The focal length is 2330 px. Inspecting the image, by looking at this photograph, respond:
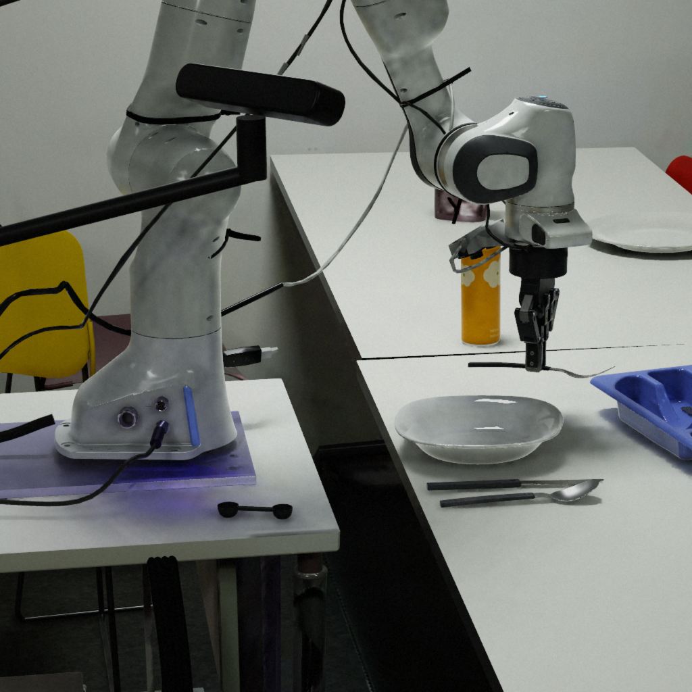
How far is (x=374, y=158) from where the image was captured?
4.712m

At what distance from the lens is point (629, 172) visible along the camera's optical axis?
14.907 ft

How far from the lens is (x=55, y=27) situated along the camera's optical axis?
4.655 metres

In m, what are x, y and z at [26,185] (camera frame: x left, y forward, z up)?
(0.650, 4.735, 0.326)

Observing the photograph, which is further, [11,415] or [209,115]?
[11,415]

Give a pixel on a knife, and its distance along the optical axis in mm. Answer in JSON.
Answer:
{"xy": [474, 484], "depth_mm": 2803}

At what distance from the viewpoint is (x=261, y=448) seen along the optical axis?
114.33 inches

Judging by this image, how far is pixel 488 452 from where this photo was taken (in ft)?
9.386

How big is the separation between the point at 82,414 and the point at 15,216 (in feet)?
6.553

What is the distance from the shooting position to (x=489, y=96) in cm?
481.2

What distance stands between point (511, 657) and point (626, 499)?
48.5 centimetres

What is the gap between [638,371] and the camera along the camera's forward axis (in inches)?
122.49

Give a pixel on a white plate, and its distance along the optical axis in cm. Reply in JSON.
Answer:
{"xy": [636, 233], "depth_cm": 403.1}

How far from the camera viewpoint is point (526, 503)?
9.060 feet

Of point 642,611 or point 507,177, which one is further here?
point 507,177

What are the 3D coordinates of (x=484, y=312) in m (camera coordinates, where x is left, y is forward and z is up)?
(-0.201, 3.380, 0.049)

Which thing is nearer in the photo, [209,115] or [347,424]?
[209,115]

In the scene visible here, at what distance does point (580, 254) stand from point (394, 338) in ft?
1.958

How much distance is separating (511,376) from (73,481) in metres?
0.748
